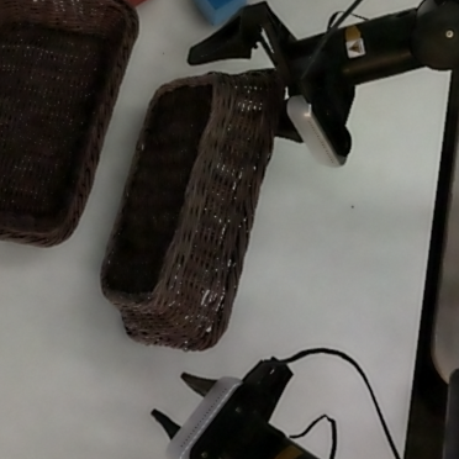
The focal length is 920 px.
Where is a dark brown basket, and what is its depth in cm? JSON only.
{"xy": [132, 278], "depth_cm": 92.0}
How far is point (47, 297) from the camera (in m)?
1.000
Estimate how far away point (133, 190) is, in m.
0.972
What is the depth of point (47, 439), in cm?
96.0
